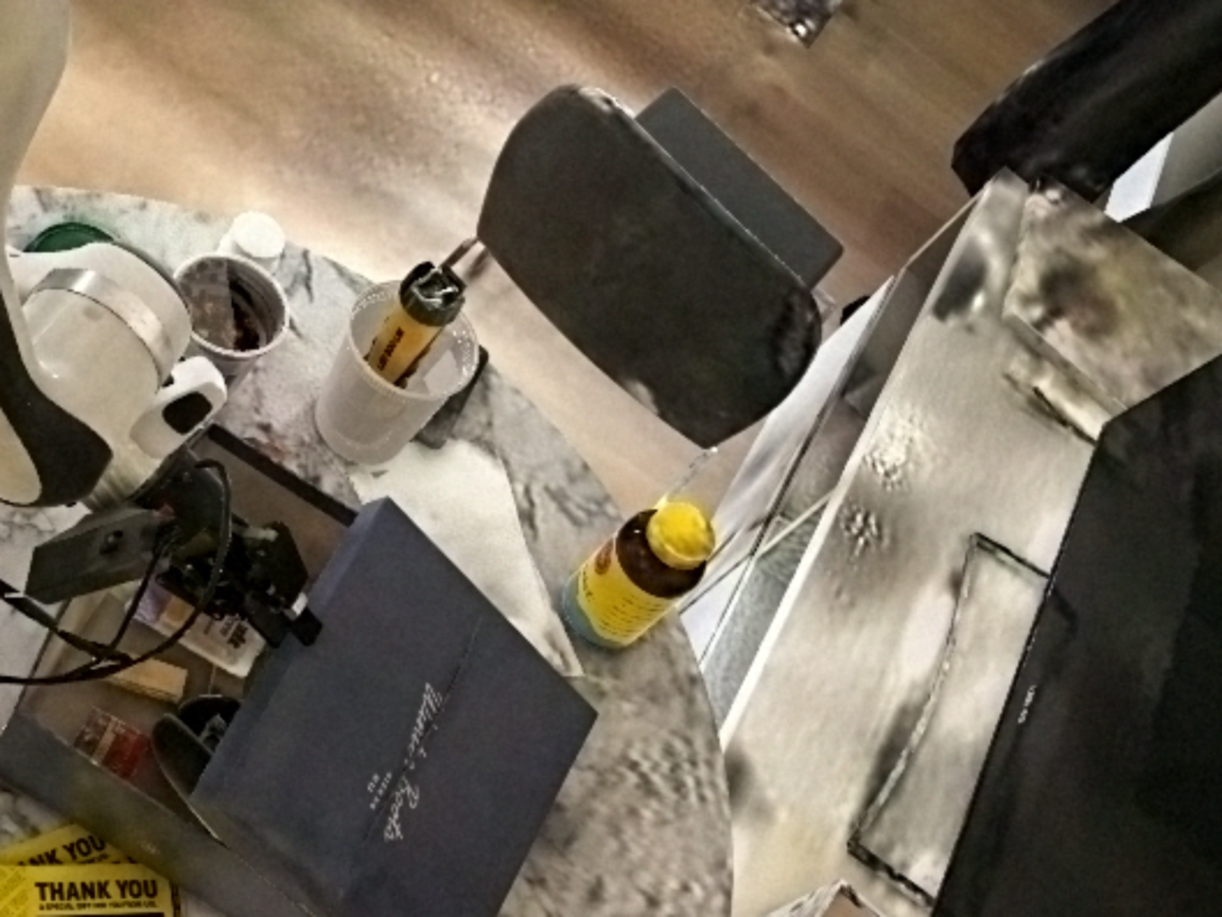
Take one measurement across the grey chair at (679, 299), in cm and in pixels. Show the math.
Actual size ≈ 42.1 cm
Opposite edges: (520, 120), (775, 407)
Size in the image = √((775 - 520)² + (407 - 120)²) = 384 px
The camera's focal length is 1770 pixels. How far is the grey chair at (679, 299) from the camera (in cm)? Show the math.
Distance = focal length × actual size / size in the image = 1770 × 42.1 / 384 = 194.1 cm
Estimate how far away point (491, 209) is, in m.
2.067
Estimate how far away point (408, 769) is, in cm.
136.0
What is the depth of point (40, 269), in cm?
109.7
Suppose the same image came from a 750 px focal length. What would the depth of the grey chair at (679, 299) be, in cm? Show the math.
Distance = focal length × actual size / size in the image = 750 × 42.1 / 384 = 82.2 cm
